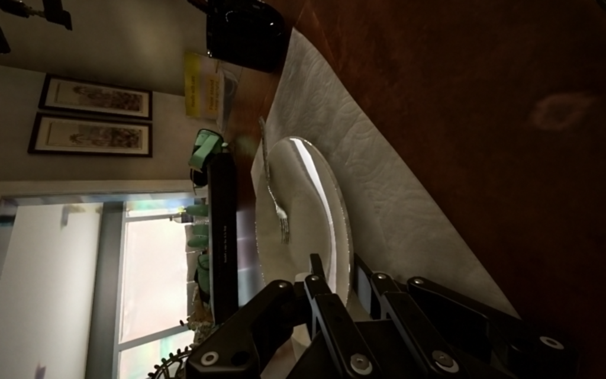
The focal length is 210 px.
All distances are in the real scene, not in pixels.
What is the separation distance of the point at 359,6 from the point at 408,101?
0.104 metres

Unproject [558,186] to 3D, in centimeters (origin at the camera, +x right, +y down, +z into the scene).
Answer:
(10.3, -0.1, 8.4)

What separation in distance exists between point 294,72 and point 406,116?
0.609 feet

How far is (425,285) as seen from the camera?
0.363ft

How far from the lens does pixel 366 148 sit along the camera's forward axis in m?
0.169

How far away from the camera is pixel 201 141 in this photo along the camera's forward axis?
2.059 feet

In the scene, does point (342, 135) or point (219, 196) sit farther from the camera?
point (219, 196)

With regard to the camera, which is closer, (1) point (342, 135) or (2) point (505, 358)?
(2) point (505, 358)

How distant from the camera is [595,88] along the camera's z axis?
76 mm

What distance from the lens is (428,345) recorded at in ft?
0.221

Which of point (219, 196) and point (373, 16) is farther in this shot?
point (219, 196)

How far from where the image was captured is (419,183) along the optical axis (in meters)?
0.131

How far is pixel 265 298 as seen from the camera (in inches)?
3.89

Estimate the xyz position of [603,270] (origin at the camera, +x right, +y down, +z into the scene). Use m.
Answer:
(0.109, 0.029, 0.075)

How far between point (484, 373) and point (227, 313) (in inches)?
25.52

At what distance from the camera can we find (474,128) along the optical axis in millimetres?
107

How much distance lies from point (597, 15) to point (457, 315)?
12.8 centimetres

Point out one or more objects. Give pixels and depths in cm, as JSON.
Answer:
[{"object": "black mug", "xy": [255, 32], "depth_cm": 27.4}, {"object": "long black box", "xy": [222, 181], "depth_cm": 57.3}, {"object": "metal decoration", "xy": [177, 358], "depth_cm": 53.6}, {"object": "silver fork", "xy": [283, 217], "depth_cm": 29.1}]
